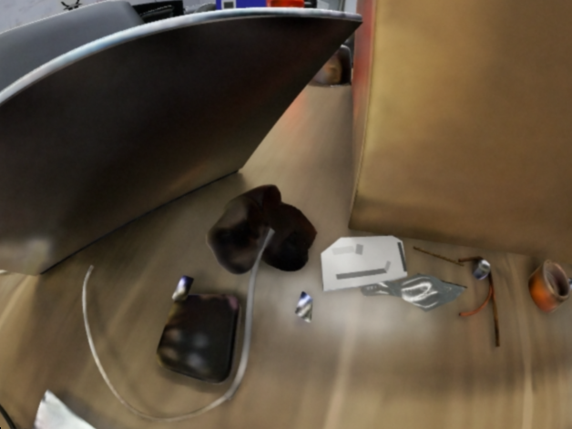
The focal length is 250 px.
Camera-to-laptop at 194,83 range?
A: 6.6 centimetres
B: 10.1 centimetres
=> B
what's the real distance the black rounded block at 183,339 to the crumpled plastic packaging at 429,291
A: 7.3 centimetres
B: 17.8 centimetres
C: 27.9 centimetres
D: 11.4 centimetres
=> B
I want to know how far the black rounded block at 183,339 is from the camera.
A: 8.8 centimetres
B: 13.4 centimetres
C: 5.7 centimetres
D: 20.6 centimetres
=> B
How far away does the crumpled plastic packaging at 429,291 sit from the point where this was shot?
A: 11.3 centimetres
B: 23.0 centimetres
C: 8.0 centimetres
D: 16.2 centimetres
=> D
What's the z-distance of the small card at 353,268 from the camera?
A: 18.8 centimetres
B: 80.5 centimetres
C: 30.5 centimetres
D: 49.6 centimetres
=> A
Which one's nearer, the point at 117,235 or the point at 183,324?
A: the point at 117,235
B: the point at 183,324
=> B
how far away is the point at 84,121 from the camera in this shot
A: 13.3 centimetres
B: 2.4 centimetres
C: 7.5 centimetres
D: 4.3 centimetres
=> C
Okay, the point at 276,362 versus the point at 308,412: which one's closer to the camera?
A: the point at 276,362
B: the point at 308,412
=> B
